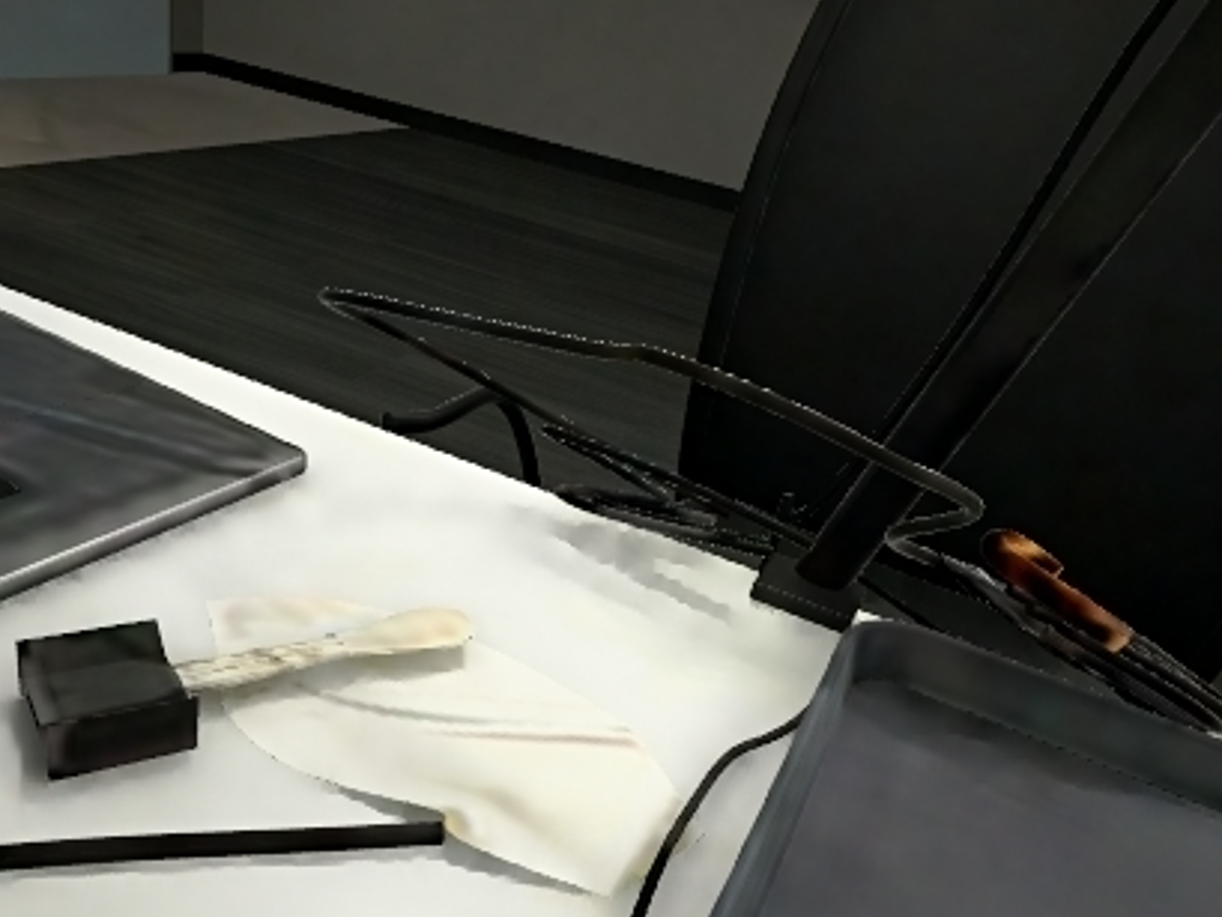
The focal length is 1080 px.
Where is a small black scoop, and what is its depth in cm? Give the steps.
Location: (118, 697)
Endpoints: (33, 711), (471, 623)
Span in the image = sqrt((471 - 33)^2 + (711 - 623)^2) = 447 px
True span: about 15.1 cm
Depth = focal length * true span / span in the image = 1080 * 15.1 / 447 = 36.5 cm
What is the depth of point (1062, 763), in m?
0.400
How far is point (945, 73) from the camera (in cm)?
82.9
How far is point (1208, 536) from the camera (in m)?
0.818
